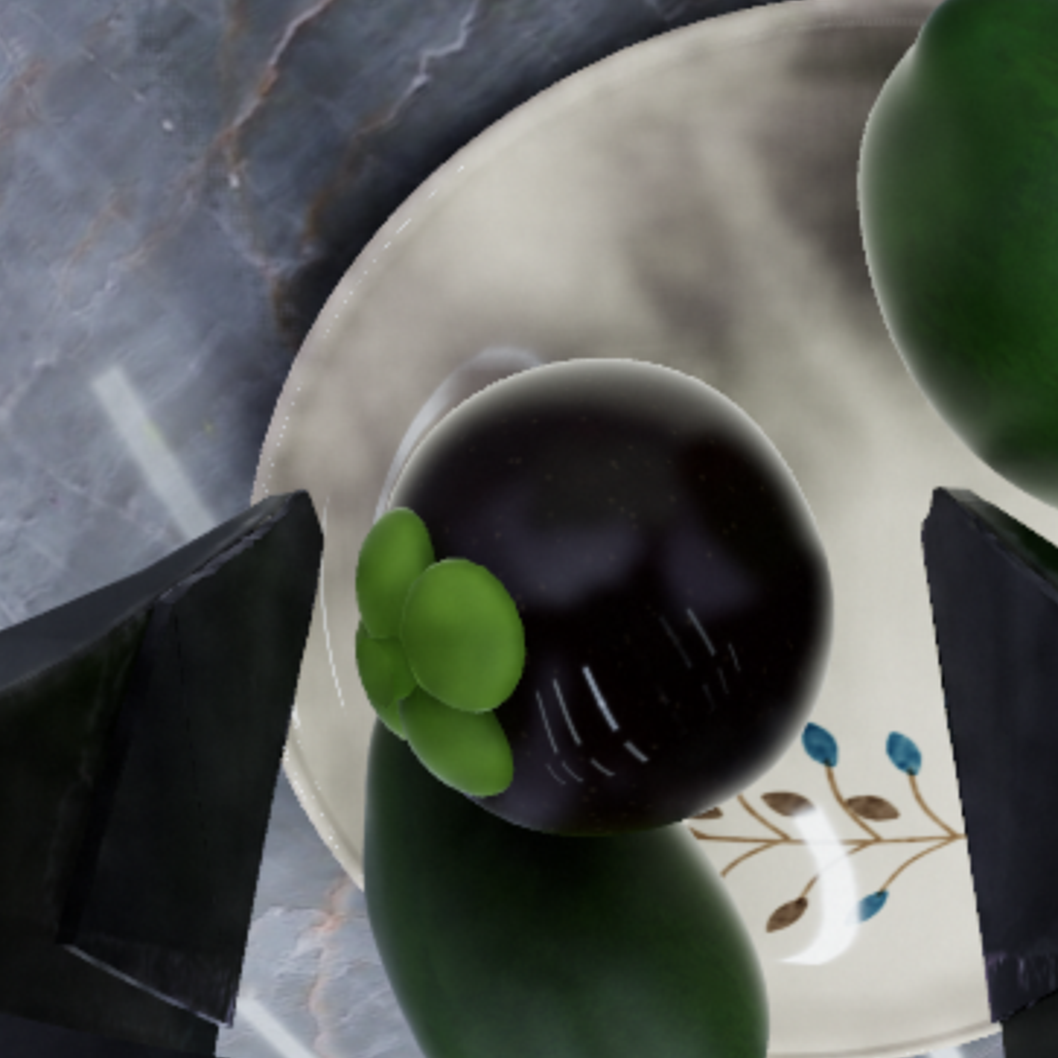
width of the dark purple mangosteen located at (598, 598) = 5.8 cm
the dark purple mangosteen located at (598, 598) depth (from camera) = 11.7 cm
